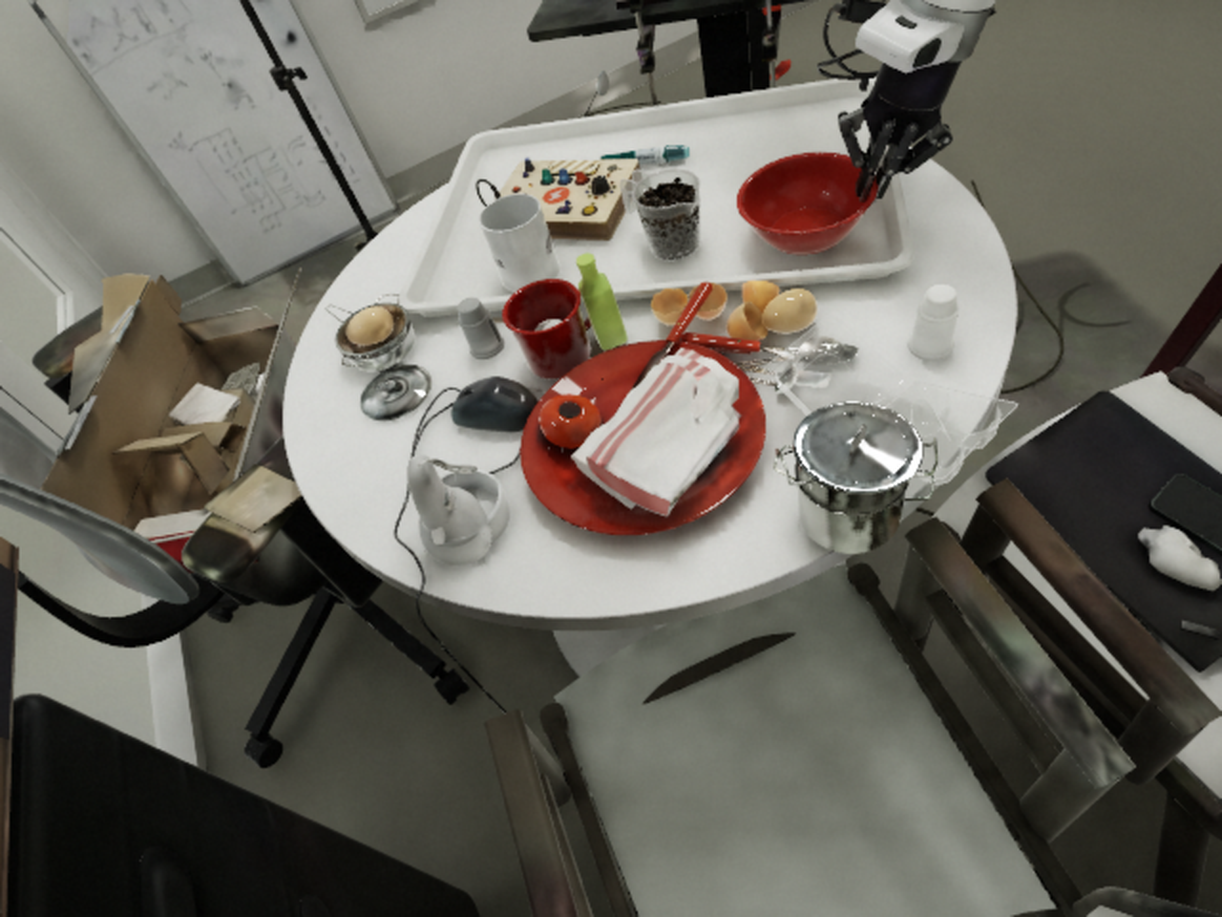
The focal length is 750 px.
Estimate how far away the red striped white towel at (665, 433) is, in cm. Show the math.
Physical size ≈ 16.2 cm
Endpoints: (617, 492), (721, 366)
Size in pixels = √((721 - 617)² + (492 - 366)²) = 163 px
Depth = focal length · physical size / size in pixels = 750 · 16.2 / 163 = 74.5 cm
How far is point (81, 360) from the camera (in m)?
1.159
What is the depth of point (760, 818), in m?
0.880
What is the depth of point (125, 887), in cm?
52.7
